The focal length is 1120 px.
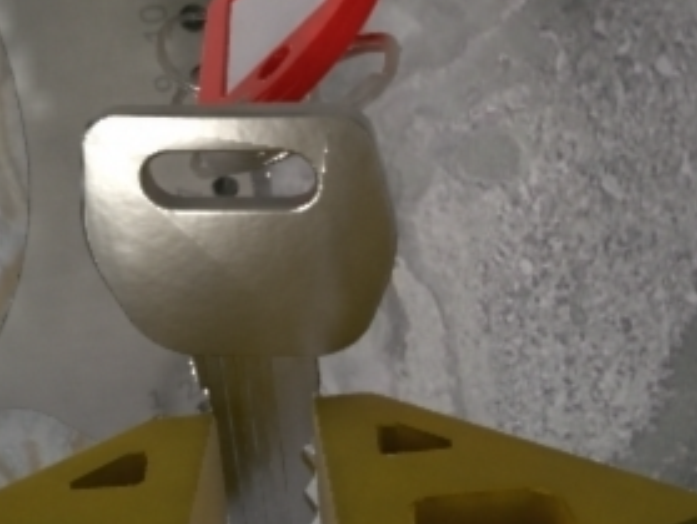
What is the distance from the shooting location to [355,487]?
78 mm

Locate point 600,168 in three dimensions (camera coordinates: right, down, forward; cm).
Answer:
(4.3, -1.6, 19.0)

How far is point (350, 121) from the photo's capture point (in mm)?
79

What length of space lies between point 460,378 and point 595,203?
41 millimetres

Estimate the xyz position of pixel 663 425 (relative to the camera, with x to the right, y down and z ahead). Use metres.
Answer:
(0.061, 0.031, 0.221)

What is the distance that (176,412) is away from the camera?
0.657 feet

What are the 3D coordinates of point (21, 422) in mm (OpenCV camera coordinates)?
(-58, 28, 203)

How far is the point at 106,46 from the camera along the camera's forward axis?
0.539 feet

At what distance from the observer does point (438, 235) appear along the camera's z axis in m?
0.193

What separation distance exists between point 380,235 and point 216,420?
0.96 inches

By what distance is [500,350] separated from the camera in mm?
207

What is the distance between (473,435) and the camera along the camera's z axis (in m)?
0.085

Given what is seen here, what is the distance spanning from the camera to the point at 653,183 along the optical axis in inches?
7.59

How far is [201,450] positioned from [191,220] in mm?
18

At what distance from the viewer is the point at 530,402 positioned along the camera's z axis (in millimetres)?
214

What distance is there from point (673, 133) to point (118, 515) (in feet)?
0.448
